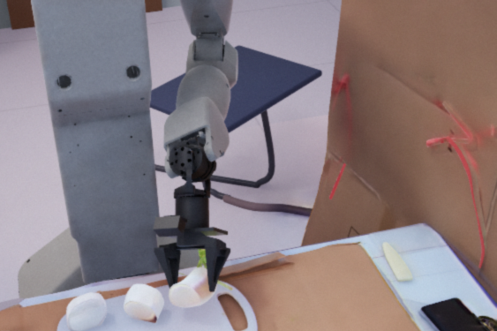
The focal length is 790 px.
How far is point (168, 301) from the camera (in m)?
1.356
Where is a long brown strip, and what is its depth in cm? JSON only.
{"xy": [230, 269], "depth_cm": 141.5}
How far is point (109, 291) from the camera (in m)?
1.392
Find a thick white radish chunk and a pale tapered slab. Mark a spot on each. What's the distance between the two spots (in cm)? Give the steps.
Thick white radish chunk: at (88, 315), depth ≈ 129.4 cm
Pale tapered slab: at (394, 264), depth ≈ 142.0 cm
Gap across the image ≈ 53.3 cm
Depth gap = 142.0 - 129.4 = 12.6 cm
Straight-line distance = sqrt(gap across the image^2 + depth gap^2) = sqrt(53.3^2 + 12.6^2) = 54.8 cm
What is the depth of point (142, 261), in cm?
167.9
